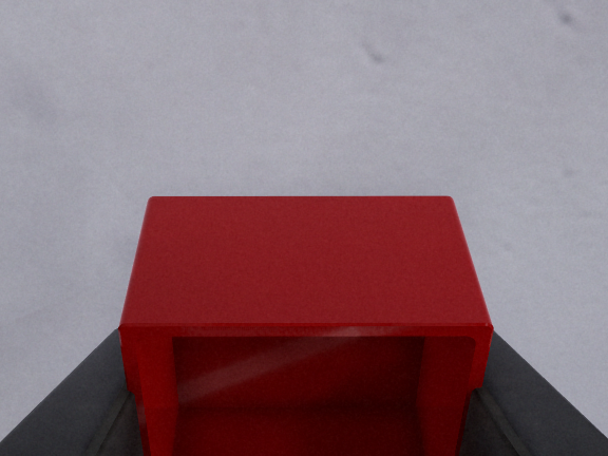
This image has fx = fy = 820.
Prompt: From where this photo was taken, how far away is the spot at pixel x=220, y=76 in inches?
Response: 4.9 inches

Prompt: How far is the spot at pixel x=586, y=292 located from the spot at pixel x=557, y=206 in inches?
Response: 0.9 inches

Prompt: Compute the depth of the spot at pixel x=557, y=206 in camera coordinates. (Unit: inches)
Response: 5.7 inches

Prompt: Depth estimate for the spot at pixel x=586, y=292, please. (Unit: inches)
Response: 6.2 inches

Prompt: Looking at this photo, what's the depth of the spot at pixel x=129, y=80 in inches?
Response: 4.8 inches

